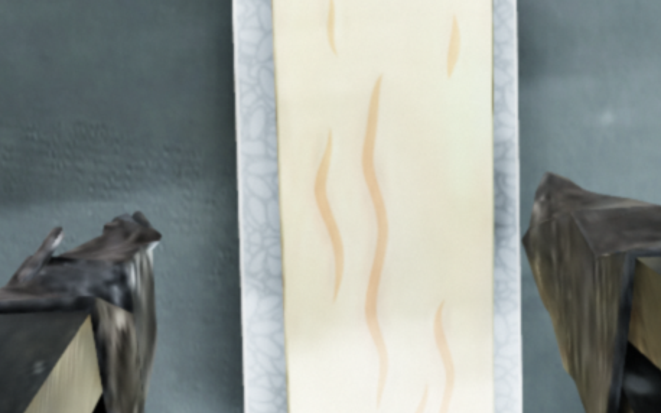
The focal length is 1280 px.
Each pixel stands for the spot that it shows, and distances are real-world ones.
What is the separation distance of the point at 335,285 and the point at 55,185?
1.96 inches

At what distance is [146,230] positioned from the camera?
0.142m

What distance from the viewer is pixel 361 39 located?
0.146 metres

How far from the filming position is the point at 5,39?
0.175 m

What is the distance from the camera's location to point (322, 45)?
0.479 ft

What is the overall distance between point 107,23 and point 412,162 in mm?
52

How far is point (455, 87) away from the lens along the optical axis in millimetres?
148

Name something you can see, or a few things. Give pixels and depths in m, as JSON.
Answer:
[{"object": "yellow block", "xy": [339, 44], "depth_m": 0.146}]

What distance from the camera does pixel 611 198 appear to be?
14.0cm

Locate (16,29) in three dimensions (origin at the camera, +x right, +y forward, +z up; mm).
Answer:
(-44, 175, 24)

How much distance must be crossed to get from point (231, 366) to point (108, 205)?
1.17 inches

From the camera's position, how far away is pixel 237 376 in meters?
0.189

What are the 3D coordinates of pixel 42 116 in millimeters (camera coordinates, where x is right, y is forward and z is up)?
(-40, 178, 13)

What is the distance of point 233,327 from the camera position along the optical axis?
187 mm
